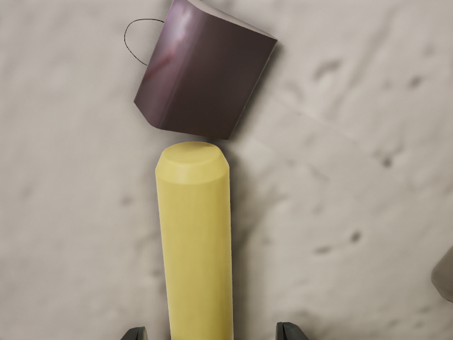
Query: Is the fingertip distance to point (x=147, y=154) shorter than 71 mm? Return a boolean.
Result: True
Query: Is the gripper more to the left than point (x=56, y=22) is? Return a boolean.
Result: False
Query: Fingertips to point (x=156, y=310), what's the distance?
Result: About 15 mm.
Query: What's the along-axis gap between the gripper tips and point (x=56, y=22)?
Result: About 10 mm.
